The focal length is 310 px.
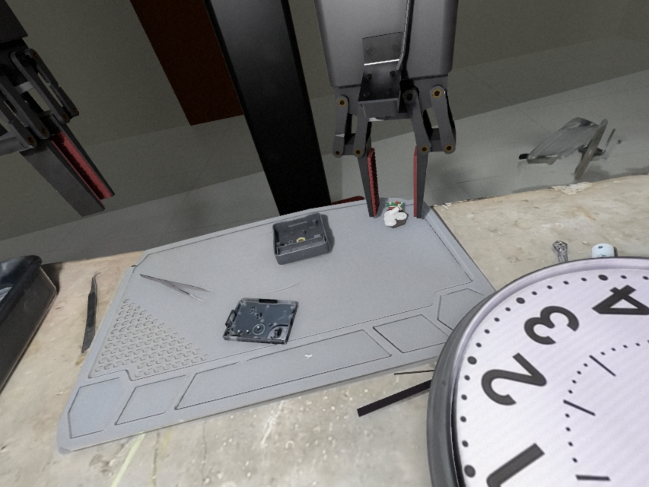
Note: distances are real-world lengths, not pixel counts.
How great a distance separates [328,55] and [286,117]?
1.756 ft

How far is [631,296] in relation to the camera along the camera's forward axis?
0.667 ft

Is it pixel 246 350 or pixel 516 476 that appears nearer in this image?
pixel 516 476

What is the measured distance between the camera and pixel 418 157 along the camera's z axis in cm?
27.8

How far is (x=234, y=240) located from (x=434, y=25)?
0.282 metres

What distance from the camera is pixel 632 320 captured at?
0.193 metres

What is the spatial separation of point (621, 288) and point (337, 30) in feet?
0.853

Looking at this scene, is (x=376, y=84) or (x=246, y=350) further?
(x=246, y=350)

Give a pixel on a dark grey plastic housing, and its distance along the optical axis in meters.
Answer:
(308, 226), 0.356 meters

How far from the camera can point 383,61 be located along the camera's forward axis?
22.2 cm

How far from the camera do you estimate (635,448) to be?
15.1 centimetres

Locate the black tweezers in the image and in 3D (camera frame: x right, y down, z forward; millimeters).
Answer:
[93, 329], at (-228, 85, 306)

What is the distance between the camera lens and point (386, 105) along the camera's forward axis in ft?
0.709

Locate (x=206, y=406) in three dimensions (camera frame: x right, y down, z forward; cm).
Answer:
(-8.6, 11.9, 22.7)

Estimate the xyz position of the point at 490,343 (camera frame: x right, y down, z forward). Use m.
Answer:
(0.105, 0.064, 0.199)

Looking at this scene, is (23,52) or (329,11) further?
(23,52)

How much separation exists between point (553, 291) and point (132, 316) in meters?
0.365

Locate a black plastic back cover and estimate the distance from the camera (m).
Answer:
(270, 323), 0.269 m

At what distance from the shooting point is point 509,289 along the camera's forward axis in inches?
8.41

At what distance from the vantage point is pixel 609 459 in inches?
5.90
